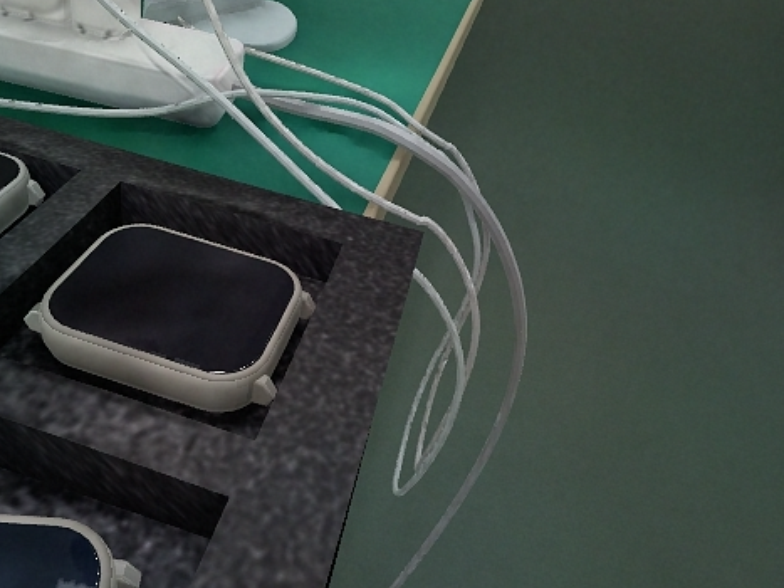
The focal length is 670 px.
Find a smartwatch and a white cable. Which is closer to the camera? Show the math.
Smartwatch: pixel (168, 328), depth ≈ 13.1 cm
White cable: pixel (210, 12), depth ≈ 29.1 cm
Compare the depths: 13.1 < 29.1
Closer to the camera: smartwatch
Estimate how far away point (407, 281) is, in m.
0.152
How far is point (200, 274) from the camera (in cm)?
14.4
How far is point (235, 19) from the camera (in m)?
0.456
